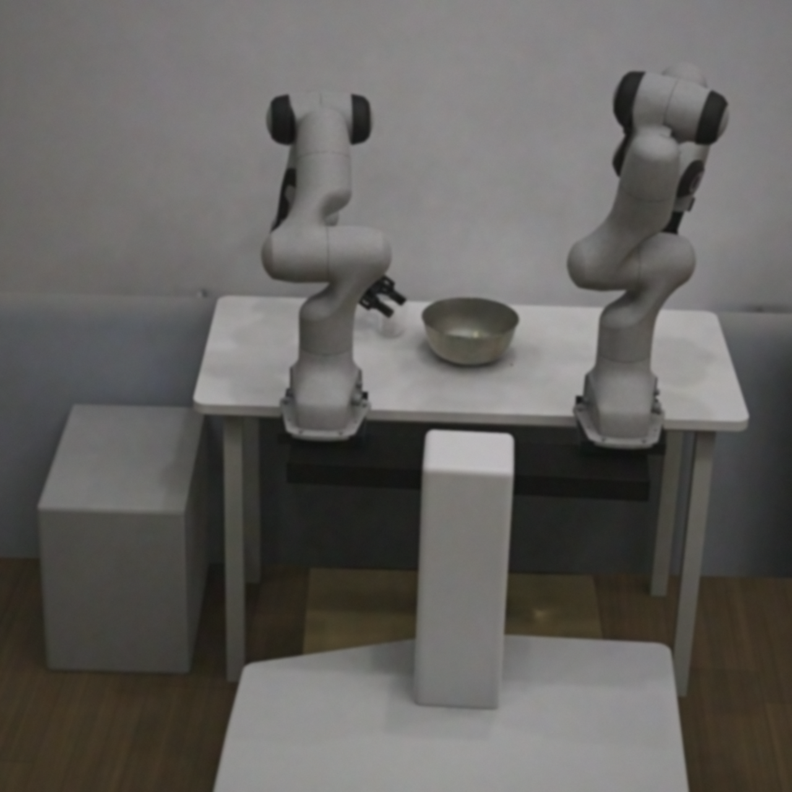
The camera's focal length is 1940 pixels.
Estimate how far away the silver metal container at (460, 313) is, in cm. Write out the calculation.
Physical span ~ 19.7 cm
Opposite edges: (425, 330), (515, 330)
Span in the image = 515 - 425 = 90 px
Depth = focal length * physical span / span in the image = 1940 * 19.7 / 90 = 424.6 cm
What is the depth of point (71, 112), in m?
4.392
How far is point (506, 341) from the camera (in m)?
4.249
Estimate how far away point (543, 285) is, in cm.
457.4
